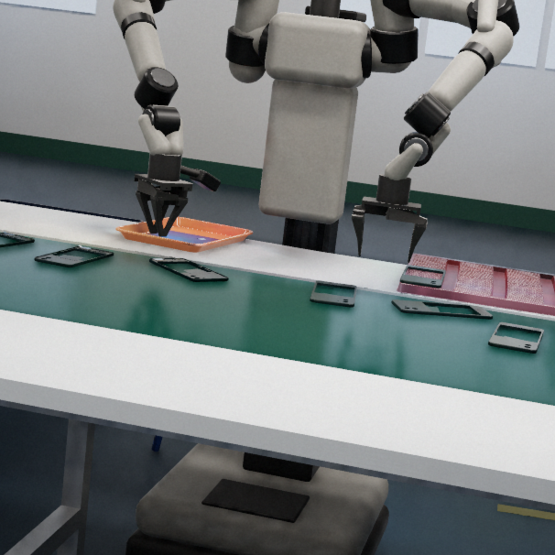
the depth at the orange tray near (183, 224)? ~261 cm
What distance separates the red ribbed panel near (499, 278) from the camera? ~242 cm
How far back from the lens is the point at (378, 190)? ~217 cm
What's the camera depth reading for the point at (392, 41)? ~246 cm
What's the depth of the point at (184, 463) in this frame? ~281 cm
For the point at (292, 417) and the point at (505, 288), which is farther from the camera? the point at (505, 288)
Estimate how far from the lens the point at (341, 346) is. ~181 cm
Camera-to-point at (310, 211) range? ~256 cm
